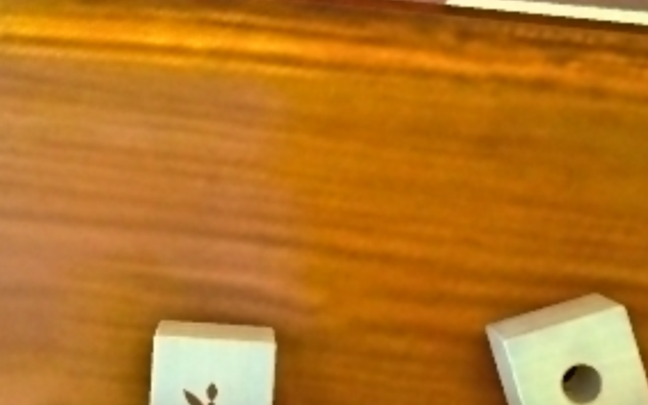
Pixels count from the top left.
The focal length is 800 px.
The range from the camera to the spot at (x=303, y=266) is 212 millimetres.
The range from the camera to the small block near (x=566, y=337) is 206 millimetres.
The distance from the camera to the spot at (x=223, y=24) is 203 millimetres.
